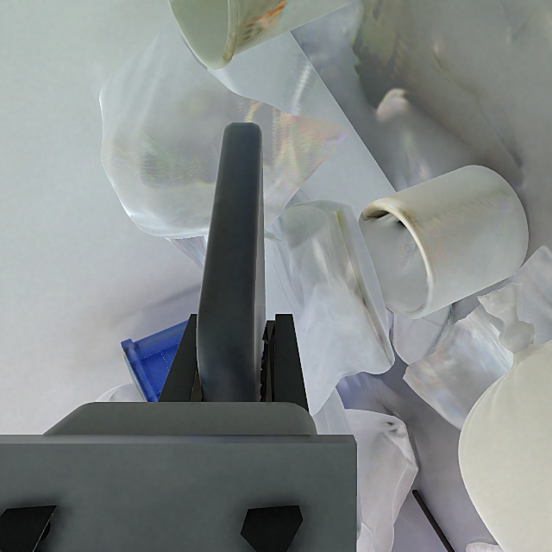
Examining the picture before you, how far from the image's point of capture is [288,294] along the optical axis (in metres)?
0.54

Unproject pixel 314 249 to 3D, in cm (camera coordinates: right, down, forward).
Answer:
(3.0, -2.0, 45.7)

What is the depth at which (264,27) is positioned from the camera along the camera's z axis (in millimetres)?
433

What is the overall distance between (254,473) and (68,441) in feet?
0.04

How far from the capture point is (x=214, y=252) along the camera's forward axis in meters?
0.11

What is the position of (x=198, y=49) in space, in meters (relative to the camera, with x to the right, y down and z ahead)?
(-0.064, -0.188, 0.493)

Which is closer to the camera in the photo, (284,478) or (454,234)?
(284,478)

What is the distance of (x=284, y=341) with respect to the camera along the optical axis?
0.13 meters

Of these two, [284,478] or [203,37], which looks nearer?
[284,478]

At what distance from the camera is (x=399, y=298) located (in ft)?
1.51

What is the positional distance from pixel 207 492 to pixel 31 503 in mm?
12

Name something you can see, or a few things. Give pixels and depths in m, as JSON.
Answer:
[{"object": "white cylindrical container", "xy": [420, 264], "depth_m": 0.482}, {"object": "black cable", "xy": [430, 517], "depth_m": 0.766}]

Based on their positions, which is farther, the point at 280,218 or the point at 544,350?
the point at 280,218

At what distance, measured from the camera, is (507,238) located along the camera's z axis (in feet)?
1.33

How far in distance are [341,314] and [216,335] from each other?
1.110ft

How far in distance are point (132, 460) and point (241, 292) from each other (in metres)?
0.07

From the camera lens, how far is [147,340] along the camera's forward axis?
3.758 feet

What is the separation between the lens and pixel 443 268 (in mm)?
391
